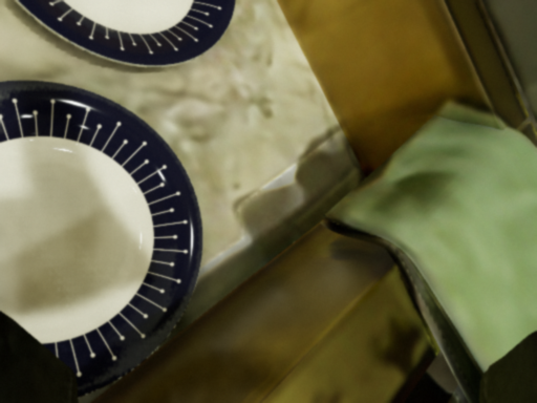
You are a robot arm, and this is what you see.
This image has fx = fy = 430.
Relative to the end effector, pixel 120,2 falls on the left.
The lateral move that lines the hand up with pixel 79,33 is 4 inches to the left.
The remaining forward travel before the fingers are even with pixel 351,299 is 3 inches.
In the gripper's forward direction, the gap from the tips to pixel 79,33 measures 6 inches.
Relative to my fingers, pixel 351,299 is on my right.
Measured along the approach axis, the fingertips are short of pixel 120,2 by 7 inches.
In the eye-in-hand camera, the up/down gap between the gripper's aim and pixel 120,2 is 5 inches up.
